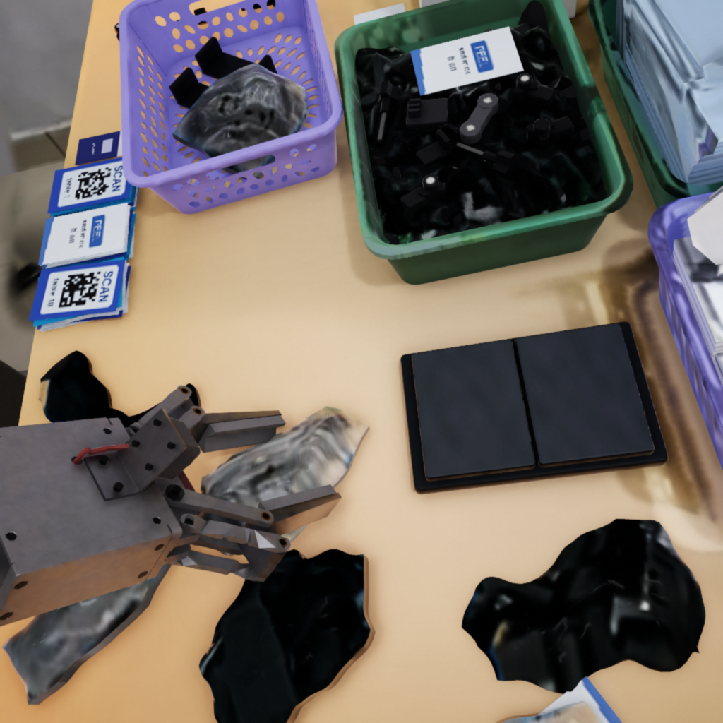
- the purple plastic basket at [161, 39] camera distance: 66.0 cm
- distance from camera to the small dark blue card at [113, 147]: 64.3 cm
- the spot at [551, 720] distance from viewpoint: 36.4 cm
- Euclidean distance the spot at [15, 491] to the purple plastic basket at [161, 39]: 51.9 cm
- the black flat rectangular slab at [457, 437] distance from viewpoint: 43.1 cm
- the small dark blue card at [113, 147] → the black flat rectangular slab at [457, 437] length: 44.6 cm
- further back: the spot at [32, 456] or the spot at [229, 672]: the spot at [229, 672]
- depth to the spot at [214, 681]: 39.7 cm
